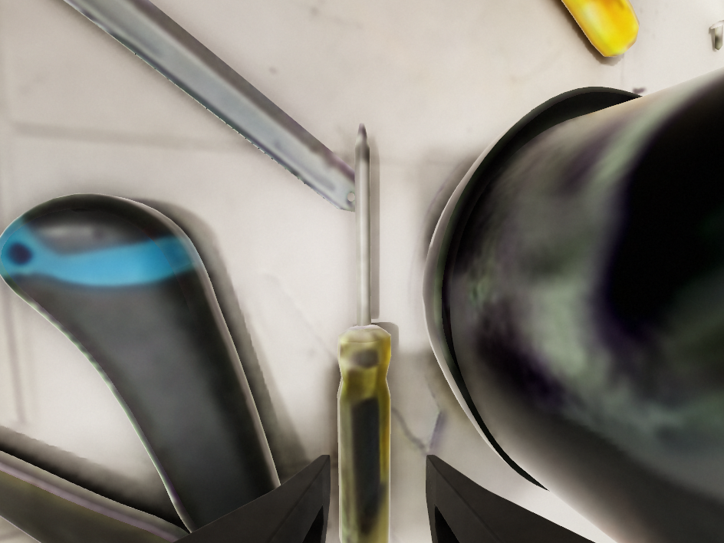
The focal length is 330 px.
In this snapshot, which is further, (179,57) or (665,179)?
(179,57)

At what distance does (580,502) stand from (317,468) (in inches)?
2.77

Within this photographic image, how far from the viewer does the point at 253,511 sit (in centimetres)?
6.1

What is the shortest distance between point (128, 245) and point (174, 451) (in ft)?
0.207

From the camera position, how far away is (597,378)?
0.220 feet

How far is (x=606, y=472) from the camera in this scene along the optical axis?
0.069 metres

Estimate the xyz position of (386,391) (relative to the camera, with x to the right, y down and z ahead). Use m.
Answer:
(0.009, 0.044, 0.119)

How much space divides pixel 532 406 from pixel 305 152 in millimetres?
107

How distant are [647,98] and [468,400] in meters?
0.103

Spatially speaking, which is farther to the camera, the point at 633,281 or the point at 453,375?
the point at 453,375

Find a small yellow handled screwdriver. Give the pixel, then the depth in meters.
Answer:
(357,455), 0.116 meters

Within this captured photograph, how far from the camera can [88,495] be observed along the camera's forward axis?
10.0 centimetres

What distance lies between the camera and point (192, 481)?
0.342ft

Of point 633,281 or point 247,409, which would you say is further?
point 247,409

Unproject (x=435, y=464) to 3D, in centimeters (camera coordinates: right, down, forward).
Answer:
(2.1, 5.4, 9.1)

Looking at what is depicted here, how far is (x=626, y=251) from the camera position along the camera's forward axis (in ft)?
0.215

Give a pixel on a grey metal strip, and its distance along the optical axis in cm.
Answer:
[212,93], 11.0 cm

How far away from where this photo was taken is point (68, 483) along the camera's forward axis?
100 mm

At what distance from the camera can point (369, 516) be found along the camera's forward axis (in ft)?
0.382
